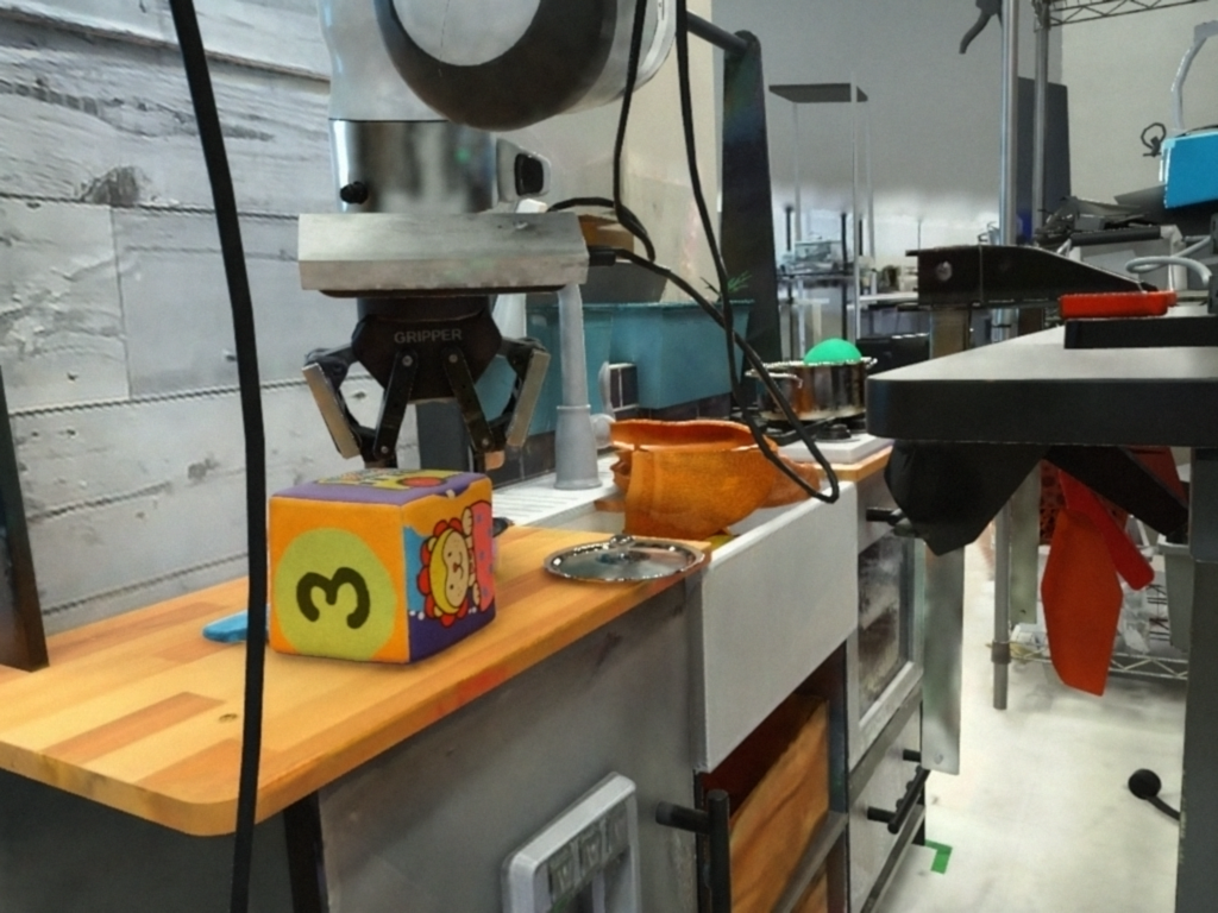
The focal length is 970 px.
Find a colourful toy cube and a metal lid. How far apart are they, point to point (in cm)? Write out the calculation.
Colourful toy cube: pixel (357, 540), depth ≈ 43.9 cm
Metal lid: pixel (623, 554), depth ≈ 60.5 cm
Gap in the image plane ≈ 12.5 cm
Depth gap = 60.5 - 43.9 = 16.6 cm
Total distance = sqrt(gap in the image plane^2 + depth gap^2) = sqrt(12.5^2 + 16.6^2) = 20.8 cm
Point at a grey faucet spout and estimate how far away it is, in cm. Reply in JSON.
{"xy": [575, 382], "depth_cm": 88.1}
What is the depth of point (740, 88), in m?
1.280
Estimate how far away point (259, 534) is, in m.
0.182
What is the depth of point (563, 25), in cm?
36.1
